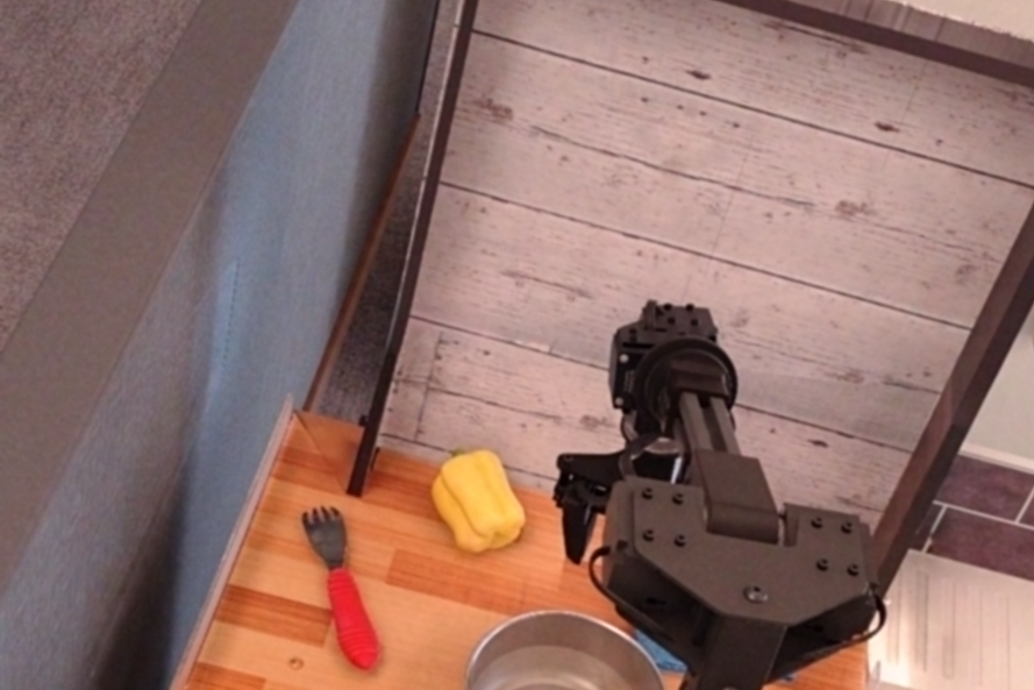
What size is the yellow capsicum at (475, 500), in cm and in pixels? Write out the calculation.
Real size ≈ 7.1 cm
Endpoints: (452, 451), (498, 547)
Size in pixels = √((498 − 452)² + (547 − 451)²) = 106 px
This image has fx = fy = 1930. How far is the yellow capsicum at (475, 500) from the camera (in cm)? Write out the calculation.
Distance from the camera = focal length × real size / size in pixels = 1930 × 7.1 / 106 = 129.3 cm
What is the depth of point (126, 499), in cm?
112.4
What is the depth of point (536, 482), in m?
1.272
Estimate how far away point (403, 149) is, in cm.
232.0
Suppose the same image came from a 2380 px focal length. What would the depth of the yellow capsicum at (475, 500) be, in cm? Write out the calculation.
Distance from the camera = focal length × real size / size in pixels = 2380 × 7.1 / 106 = 159.4 cm
